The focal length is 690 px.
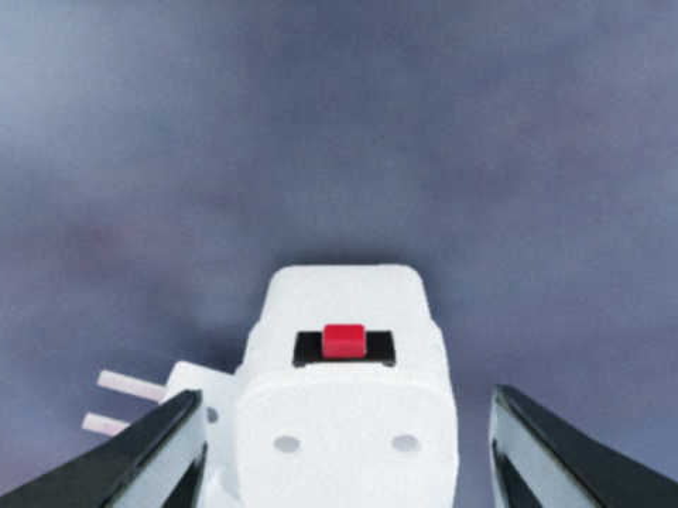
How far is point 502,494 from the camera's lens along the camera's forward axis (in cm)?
13.3

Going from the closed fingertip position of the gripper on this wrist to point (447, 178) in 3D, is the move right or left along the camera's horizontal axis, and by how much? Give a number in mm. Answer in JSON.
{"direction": "right", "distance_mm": 21}

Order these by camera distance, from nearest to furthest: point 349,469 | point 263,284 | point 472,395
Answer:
point 349,469
point 263,284
point 472,395

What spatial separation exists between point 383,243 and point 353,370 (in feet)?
0.153

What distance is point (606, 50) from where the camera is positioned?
13.0 centimetres

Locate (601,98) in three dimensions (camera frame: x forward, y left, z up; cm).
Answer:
(13.6, -5.2, 3.1)

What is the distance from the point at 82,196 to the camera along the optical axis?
15.3 centimetres

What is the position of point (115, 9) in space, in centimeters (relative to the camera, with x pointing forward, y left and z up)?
(12.6, 4.1, 4.5)

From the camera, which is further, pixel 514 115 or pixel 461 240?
pixel 461 240

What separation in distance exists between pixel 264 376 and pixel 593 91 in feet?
0.278

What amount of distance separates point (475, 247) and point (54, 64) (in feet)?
0.322

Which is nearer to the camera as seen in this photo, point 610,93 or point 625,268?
point 610,93

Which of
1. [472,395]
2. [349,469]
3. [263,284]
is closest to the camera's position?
[349,469]

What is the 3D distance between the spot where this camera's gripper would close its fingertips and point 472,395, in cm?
6.1

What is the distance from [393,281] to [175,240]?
0.052 meters

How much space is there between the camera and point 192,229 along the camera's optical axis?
0.159 m

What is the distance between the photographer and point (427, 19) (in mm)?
126

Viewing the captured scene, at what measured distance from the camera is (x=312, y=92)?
0.136 meters

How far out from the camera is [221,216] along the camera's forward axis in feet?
0.512

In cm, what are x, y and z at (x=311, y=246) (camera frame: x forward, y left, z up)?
(16.1, 0.6, 0.2)

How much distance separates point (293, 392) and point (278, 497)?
0.026 m

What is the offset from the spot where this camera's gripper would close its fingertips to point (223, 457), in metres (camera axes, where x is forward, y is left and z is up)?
(0.012, 0.030, -0.012)

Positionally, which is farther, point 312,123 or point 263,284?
point 263,284

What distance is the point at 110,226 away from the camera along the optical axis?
158 mm

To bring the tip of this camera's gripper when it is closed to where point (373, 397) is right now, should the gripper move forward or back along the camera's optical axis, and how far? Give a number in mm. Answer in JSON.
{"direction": "back", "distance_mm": 26}

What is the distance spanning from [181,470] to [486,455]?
12.4 cm

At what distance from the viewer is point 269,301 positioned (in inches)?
5.98
